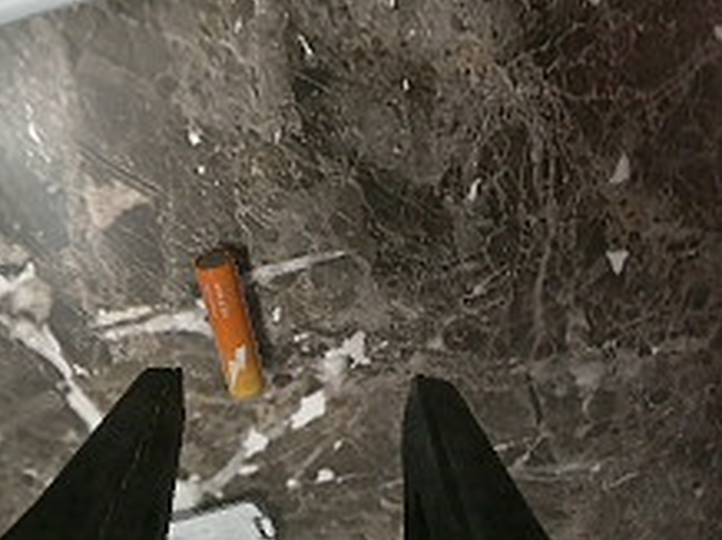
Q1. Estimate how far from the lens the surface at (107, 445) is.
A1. 7.9 cm

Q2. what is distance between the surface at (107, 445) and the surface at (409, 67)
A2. 10.1 cm

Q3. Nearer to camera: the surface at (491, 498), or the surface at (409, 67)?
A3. The surface at (491, 498)

